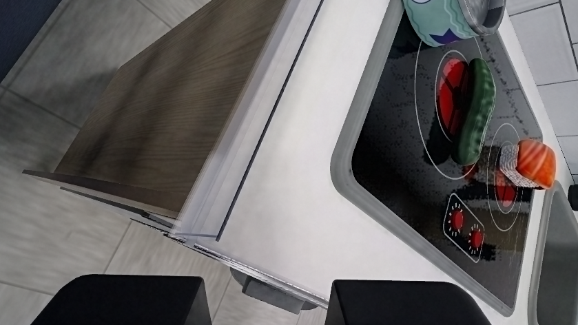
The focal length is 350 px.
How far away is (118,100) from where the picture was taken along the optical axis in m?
0.54

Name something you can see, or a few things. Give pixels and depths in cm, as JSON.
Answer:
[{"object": "green cucumber", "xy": [477, 74], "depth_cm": 23.0}]

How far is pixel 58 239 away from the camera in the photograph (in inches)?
25.72

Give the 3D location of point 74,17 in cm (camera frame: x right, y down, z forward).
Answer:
(-41.8, -28.2, 68.0)

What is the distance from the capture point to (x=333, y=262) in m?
0.16

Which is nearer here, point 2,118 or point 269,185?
point 269,185

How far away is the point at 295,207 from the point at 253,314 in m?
0.92

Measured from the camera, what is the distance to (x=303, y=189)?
0.14m

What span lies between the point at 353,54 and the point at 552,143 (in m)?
0.37

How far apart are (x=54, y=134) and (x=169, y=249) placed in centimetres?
33.9

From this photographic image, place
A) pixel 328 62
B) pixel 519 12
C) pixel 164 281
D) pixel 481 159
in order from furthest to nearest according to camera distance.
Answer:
pixel 519 12 → pixel 481 159 → pixel 328 62 → pixel 164 281

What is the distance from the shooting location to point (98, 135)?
1.703 ft

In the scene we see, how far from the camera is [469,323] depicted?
4.3cm

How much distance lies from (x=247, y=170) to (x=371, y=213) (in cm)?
8.9

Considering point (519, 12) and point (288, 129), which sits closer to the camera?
point (288, 129)

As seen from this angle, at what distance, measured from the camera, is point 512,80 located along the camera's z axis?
305 millimetres

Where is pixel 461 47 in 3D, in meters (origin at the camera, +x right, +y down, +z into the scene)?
(0.114, -0.076, 0.235)

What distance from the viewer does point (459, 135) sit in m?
0.22
